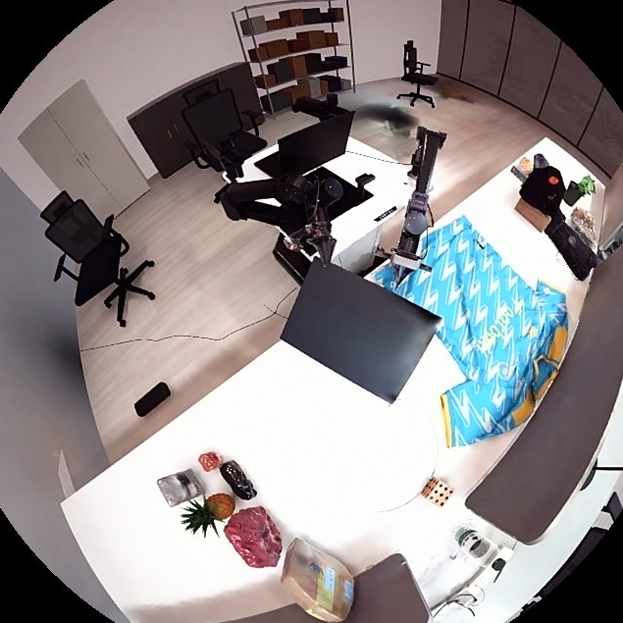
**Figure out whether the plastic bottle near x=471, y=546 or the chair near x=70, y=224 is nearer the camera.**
plastic bottle

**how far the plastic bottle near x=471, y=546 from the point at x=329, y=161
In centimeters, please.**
149.8

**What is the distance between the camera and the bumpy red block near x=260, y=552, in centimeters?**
35.2

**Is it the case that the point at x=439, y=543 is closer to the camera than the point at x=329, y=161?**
Yes

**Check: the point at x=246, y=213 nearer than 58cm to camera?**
No

